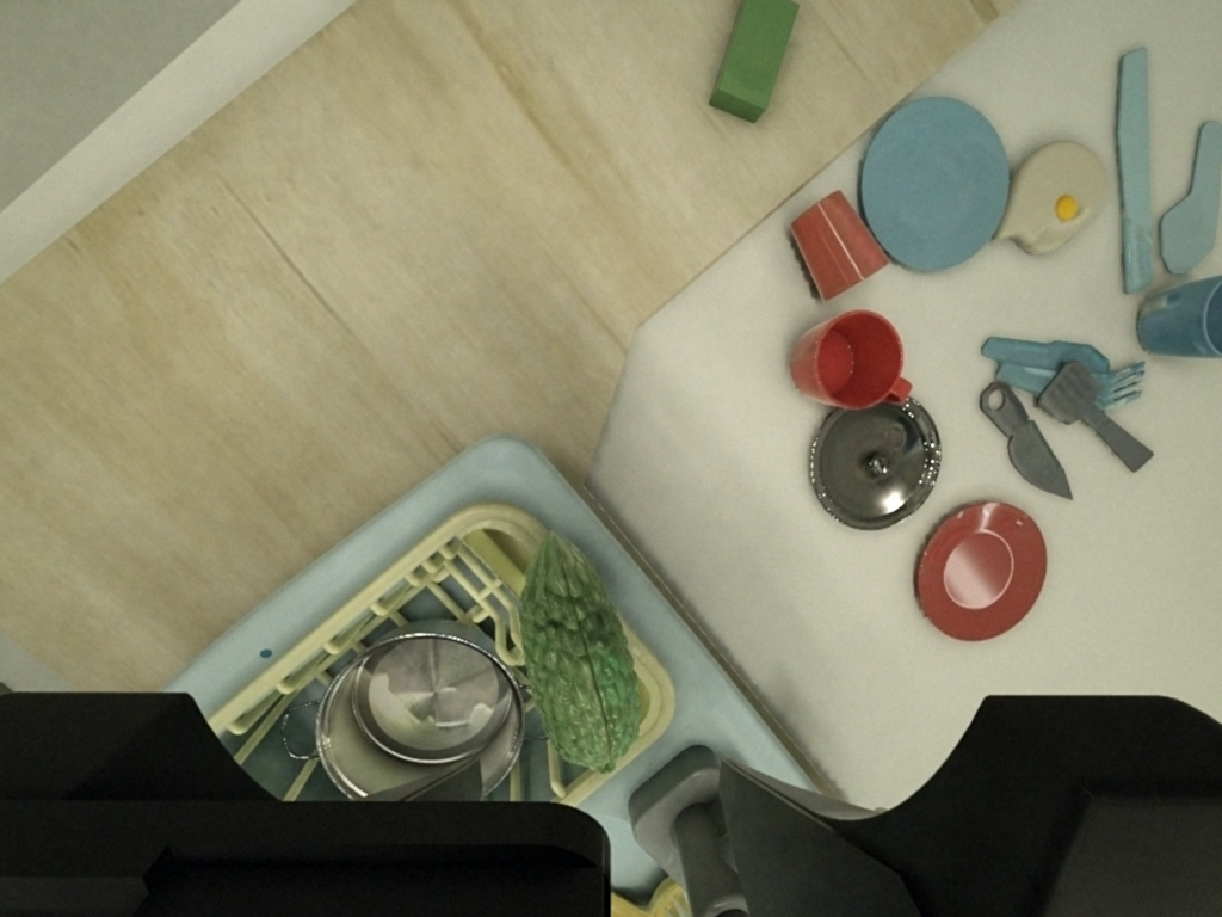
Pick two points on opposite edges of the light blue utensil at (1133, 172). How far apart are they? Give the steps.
Actual span ≈ 15.7 cm
Endpoints: (1130, 51), (1137, 292)
Apparent span = sqrt((1137 - 1130)^2 + (292 - 51)^2) = 241 px
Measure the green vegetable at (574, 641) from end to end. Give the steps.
Actual span ≈ 10.2 cm
Endpoints: (551, 531), (603, 773)
Apparent span = sqrt((603 - 551)^2 + (773 - 531)^2) = 248 px
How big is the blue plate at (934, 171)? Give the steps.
Actual span ≈ 10.6 cm
Endpoints: (934, 97), (934, 271)
Apparent span = 271 - 97 = 174 px
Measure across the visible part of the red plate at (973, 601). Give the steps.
Actual span ≈ 10.5 cm
Endpoints: (950, 636), (1015, 506)
Apparent span = sqrt((1015 - 950)^2 + (636 - 506)^2) = 145 px
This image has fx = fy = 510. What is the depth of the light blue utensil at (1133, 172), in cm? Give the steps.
Depth = focal length * actual span / apparent span = 510 * 15.7 / 241 = 33.2 cm
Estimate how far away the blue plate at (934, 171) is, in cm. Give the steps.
Depth = focal length * actual span / apparent span = 510 * 10.6 / 174 = 31.1 cm
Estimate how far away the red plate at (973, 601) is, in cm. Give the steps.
Depth = focal length * actual span / apparent span = 510 * 10.5 / 145 = 36.9 cm
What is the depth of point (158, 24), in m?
0.867
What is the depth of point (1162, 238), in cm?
36.3
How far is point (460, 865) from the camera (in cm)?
3.5
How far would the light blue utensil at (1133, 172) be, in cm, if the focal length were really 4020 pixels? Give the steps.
Depth = focal length * actual span / apparent span = 4020 * 15.7 / 241 = 261.9 cm
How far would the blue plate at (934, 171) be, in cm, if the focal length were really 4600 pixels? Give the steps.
Depth = focal length * actual span / apparent span = 4600 * 10.6 / 174 = 280.2 cm
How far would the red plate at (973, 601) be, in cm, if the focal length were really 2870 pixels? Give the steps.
Depth = focal length * actual span / apparent span = 2870 * 10.5 / 145 = 207.8 cm
